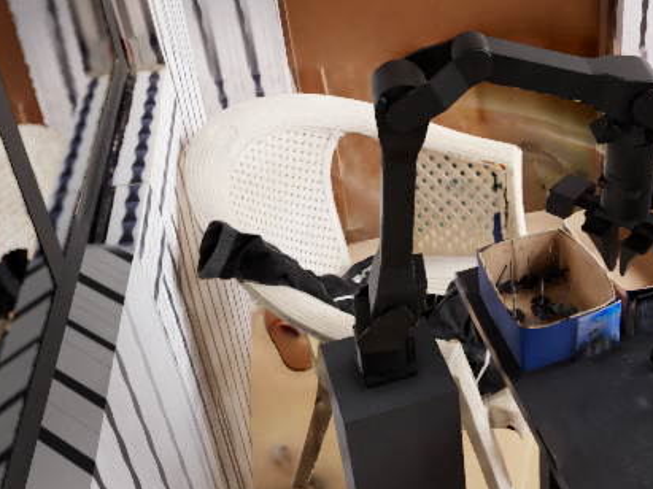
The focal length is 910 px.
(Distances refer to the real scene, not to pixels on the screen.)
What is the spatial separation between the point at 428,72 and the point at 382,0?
3.846 feet

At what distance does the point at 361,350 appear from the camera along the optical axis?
3.509 feet

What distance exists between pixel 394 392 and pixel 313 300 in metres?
0.35

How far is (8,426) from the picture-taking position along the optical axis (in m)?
0.91

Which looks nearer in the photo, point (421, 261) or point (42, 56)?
point (421, 261)

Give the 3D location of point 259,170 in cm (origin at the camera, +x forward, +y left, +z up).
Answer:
(167.8, 11.4, 13.5)

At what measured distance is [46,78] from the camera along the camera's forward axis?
1.16 meters

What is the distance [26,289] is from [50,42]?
35.8cm

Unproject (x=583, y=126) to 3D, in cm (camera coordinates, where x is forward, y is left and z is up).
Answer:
(228.7, -66.7, 30.7)

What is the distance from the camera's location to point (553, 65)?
880 mm

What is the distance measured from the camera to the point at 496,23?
210.9 centimetres

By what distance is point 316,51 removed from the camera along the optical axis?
6.954 ft

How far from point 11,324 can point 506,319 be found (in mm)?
534

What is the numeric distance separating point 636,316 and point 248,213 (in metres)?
0.74

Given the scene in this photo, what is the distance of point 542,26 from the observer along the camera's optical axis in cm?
212.0

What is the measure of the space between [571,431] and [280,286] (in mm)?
560

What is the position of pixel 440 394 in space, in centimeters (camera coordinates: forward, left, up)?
(109.2, -13.8, -17.8)

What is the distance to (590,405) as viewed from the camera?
3.402 ft

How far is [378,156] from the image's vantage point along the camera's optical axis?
230.5 centimetres
